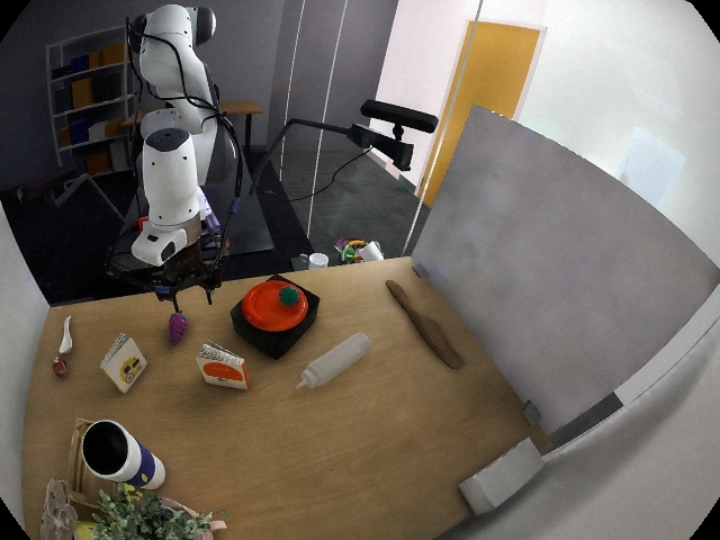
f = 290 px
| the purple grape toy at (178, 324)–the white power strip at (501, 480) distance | 73.4cm. |
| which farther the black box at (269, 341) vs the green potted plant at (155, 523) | The black box. |
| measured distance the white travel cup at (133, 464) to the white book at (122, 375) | 24.1cm. |
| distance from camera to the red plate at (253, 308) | 60.1cm. |
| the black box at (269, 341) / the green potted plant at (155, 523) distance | 40.0cm. |
